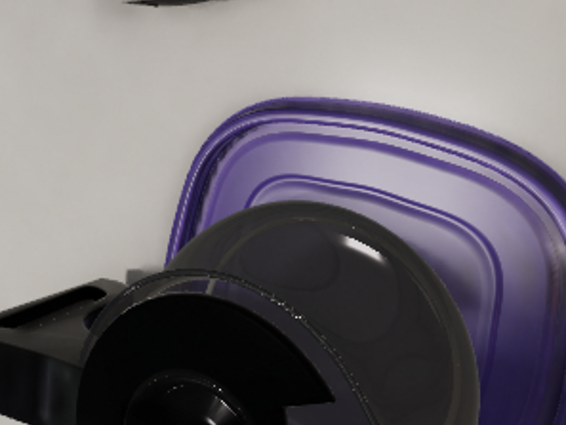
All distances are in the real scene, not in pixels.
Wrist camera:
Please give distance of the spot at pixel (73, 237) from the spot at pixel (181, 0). roughly 13.9 cm
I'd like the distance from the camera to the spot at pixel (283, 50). Looks like 26.6 cm.
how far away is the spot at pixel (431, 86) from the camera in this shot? Roughly 24.5 cm.
